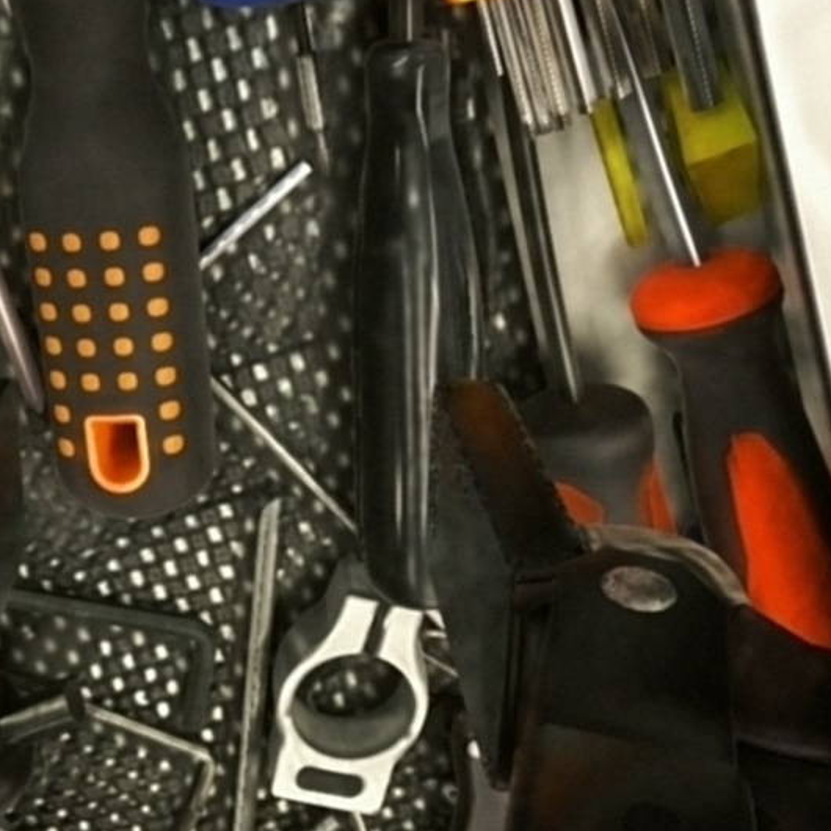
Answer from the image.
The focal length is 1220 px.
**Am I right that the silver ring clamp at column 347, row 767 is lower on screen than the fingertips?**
Yes.

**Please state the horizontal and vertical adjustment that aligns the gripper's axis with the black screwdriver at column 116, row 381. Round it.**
Left by 2 cm; down by 2 cm.

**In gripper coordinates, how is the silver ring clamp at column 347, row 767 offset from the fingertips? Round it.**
Right by 2 cm; down by 11 cm; forward by 9 cm.

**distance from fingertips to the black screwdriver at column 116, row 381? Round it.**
Approximately 8 cm.

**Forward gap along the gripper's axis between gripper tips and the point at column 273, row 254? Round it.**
Approximately 10 cm.

